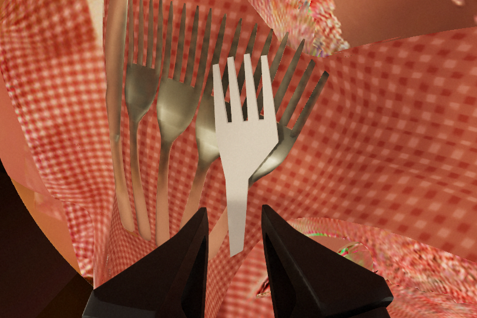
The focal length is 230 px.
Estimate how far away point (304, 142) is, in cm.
10.1
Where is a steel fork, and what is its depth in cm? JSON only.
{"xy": [278, 156], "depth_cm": 10.4}
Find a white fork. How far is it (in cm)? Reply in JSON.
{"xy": [254, 143], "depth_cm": 9.4}
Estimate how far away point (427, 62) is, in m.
0.037
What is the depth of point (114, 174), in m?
0.153
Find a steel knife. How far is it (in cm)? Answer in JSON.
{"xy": [114, 111], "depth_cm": 12.9}
